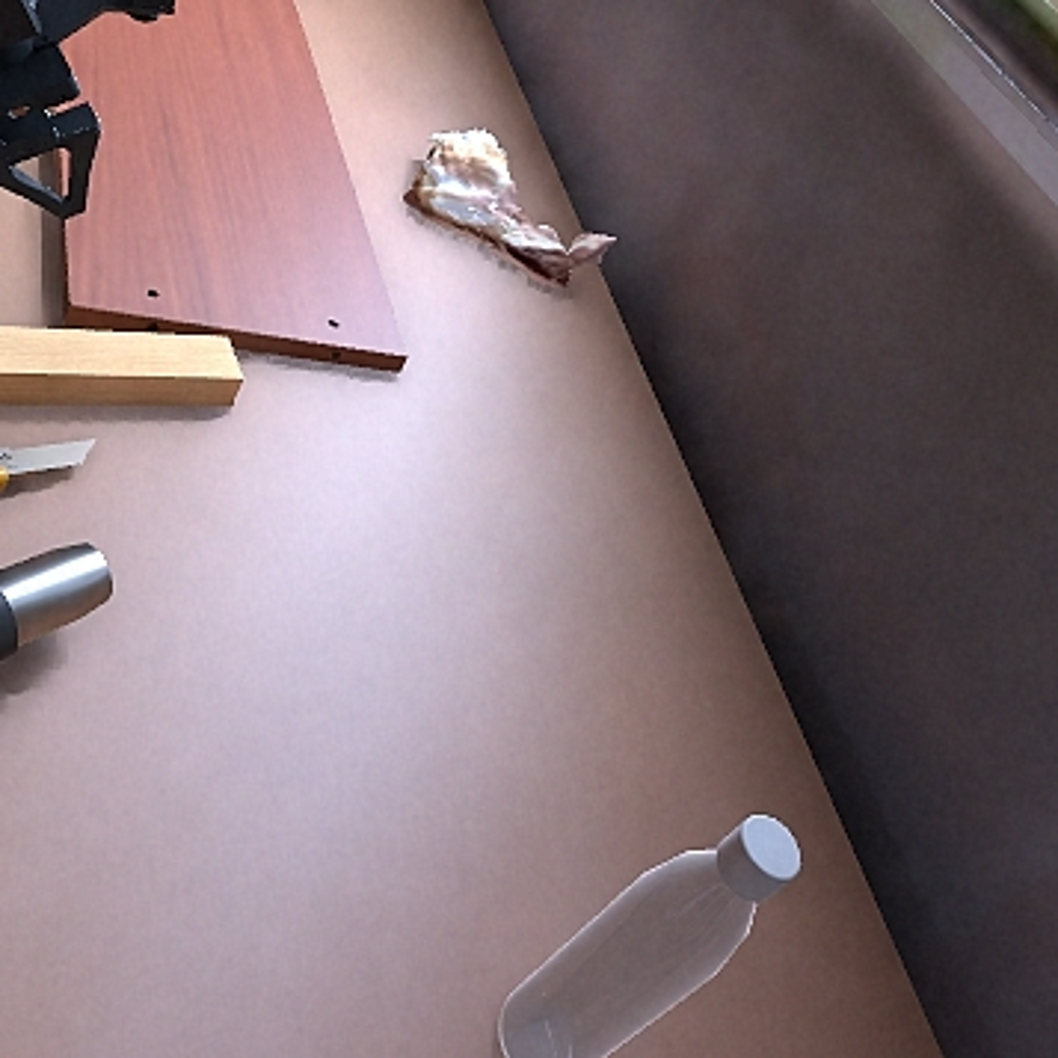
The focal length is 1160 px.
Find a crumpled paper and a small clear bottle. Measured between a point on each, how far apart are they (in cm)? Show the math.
Crumpled paper: at (463, 173), depth ≈ 103.0 cm
Small clear bottle: at (614, 979), depth ≈ 48.3 cm
Difference across the image ≈ 46.8 cm
Depth difference = 103.0 − 48.3 = 54.7 cm
Total distance = √(difference across the image² + depth difference²) = √(46.8² + 54.7²) = 72.0 cm
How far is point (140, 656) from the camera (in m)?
0.606
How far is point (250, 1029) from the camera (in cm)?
50.5
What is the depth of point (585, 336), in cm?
102.5
